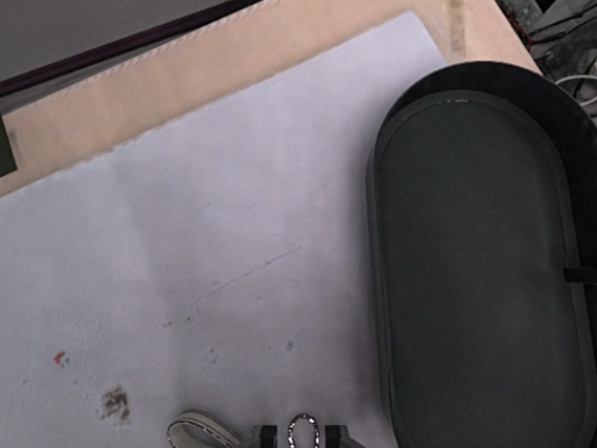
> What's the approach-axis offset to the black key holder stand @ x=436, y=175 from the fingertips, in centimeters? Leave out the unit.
0.6
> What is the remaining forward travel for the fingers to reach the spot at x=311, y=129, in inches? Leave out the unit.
0.4
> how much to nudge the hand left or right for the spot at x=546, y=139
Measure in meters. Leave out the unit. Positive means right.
+0.187
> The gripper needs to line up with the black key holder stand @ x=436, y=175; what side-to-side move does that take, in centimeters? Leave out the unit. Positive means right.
+10.1
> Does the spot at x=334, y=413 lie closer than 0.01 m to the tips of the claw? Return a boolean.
false
